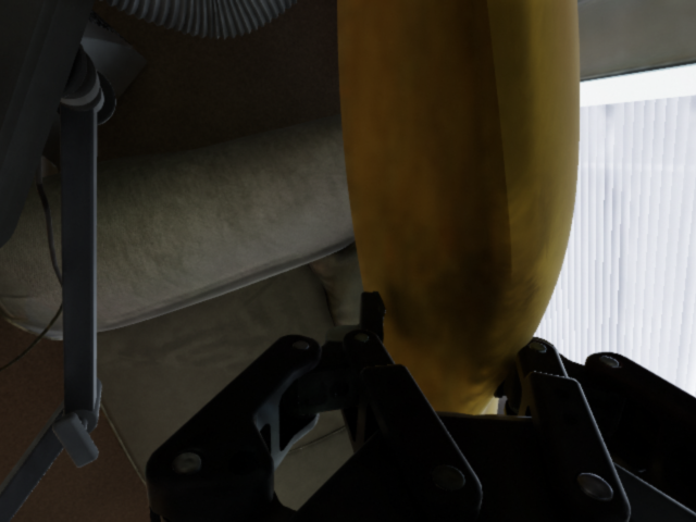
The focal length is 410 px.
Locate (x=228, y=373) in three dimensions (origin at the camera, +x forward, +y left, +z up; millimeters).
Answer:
(1026, 300, -284)

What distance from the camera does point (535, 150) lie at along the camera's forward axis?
61 millimetres

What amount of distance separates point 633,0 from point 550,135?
894 millimetres

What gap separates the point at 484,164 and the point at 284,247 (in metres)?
0.714

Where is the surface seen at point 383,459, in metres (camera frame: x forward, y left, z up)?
(0.083, -0.007, -0.040)

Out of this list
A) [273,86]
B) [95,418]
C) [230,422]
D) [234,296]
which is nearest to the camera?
[230,422]

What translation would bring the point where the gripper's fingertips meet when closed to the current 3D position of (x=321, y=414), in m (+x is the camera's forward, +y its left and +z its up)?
(1.018, 0.109, -0.426)

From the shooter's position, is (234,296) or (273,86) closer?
(234,296)

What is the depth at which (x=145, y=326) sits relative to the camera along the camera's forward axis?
35.65 inches

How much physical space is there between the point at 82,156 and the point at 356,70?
20.7 cm

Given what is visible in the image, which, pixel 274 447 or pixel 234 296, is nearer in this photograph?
pixel 274 447

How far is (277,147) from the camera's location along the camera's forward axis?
28.49 inches

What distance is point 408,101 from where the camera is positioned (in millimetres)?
85

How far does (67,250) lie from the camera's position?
264 millimetres

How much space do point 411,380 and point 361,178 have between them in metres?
0.094

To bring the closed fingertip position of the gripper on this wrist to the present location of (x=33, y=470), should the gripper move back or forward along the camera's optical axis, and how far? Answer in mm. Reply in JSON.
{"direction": "forward", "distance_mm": 137}

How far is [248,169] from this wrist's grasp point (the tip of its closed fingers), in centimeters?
58.9

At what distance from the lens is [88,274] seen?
273mm

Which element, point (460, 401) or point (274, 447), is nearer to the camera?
point (274, 447)

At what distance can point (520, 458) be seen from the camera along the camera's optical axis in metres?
0.085

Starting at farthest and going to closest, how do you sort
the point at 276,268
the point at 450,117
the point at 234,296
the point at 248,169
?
1. the point at 234,296
2. the point at 276,268
3. the point at 248,169
4. the point at 450,117

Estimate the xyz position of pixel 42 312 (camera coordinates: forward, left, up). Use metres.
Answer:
(0.616, 0.463, -0.078)

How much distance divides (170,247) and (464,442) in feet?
2.131

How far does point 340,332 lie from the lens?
0.140 m

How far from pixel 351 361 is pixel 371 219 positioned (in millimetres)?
69

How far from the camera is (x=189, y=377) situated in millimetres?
980

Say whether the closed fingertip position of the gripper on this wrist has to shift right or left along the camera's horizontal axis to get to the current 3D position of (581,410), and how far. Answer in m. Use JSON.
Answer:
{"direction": "right", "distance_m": 0.020}
